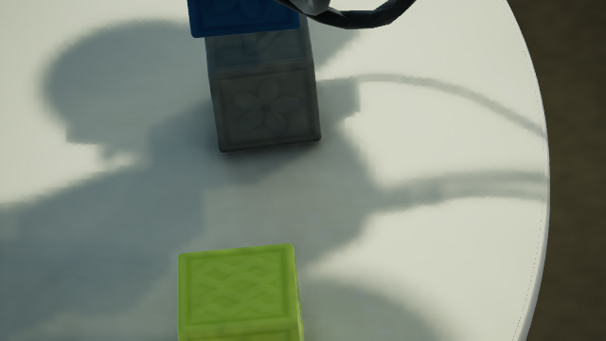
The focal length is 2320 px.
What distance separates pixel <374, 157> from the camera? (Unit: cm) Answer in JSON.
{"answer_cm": 119.4}
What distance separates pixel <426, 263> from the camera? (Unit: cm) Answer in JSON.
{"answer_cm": 113.1}
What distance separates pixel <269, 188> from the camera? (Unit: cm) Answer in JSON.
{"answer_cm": 118.3}
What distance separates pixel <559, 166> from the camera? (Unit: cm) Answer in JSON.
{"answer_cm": 227.4}
